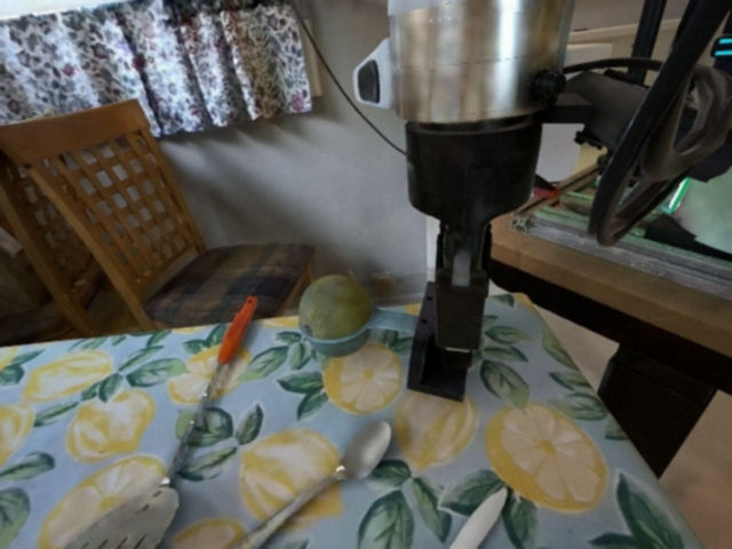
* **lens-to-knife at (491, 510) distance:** 218 mm
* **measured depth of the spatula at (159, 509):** 231 mm
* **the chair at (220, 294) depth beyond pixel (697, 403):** 580 mm
